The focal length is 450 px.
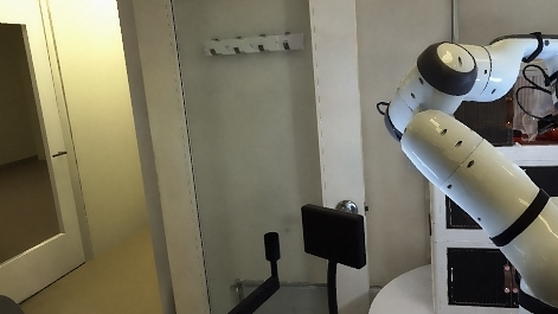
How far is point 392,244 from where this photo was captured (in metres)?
1.934

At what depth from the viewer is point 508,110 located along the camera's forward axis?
124.6 cm

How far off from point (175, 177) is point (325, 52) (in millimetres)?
856

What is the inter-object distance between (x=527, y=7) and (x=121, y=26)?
1.655m

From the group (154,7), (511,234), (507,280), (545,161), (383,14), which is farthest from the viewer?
(154,7)

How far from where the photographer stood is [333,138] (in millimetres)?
1745

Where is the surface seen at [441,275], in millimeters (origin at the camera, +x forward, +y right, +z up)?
(1437, 531, -388)

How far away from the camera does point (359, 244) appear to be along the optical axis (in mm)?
735

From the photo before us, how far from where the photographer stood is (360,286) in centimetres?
185.5

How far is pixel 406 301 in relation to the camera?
1587 millimetres

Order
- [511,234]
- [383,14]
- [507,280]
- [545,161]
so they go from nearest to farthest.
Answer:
[511,234] < [545,161] < [507,280] < [383,14]

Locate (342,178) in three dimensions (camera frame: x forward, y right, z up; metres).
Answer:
(1.771, 0.256, -0.085)

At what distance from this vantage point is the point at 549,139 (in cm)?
139.1

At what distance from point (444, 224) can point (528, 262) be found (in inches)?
32.31

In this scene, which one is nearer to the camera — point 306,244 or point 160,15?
point 306,244

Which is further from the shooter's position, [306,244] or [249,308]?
[249,308]

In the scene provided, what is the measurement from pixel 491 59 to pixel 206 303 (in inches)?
67.69

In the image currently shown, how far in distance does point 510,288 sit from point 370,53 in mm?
995

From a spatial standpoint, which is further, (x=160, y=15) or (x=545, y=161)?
(x=160, y=15)

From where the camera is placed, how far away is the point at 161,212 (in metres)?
2.151

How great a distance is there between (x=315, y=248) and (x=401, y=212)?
1179 mm

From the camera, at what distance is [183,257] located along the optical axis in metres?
2.093

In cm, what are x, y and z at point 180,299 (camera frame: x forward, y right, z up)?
(215.2, -45.5, -66.3)
